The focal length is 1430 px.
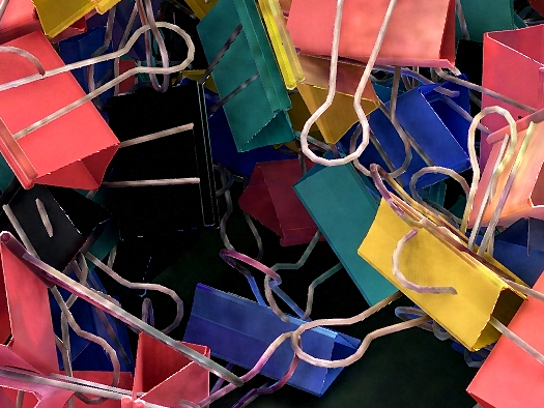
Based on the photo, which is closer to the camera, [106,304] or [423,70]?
[106,304]

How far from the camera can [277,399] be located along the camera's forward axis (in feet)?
1.281

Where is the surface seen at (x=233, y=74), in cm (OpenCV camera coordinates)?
(-1.1, -3.8, 41.3)

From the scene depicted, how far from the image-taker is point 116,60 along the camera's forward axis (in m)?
0.404

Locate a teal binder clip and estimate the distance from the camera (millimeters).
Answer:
(245,32), 403 millimeters

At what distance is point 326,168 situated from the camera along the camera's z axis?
399 mm

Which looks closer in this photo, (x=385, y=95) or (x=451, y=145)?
(x=451, y=145)

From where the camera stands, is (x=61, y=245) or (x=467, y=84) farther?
(x=467, y=84)

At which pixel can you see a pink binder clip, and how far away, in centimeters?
(353, 16), 37.2 centimeters

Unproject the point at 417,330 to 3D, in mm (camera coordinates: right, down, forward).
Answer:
(42, 37, 416)

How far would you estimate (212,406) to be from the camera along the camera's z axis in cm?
38.7

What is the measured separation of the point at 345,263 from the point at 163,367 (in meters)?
0.077

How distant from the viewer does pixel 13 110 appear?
0.364m

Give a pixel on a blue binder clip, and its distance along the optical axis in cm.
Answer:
(245, 337), 39.0 cm

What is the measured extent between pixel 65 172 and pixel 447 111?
10.8cm

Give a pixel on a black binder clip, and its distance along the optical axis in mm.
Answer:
(166, 205), 387 mm

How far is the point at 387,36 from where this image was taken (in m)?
0.367

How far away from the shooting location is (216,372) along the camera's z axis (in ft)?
1.086

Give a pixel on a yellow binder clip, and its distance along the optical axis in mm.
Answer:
(483,292), 327 mm

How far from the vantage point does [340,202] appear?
1.318ft

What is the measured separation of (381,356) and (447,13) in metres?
0.100

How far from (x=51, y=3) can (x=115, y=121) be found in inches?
1.59
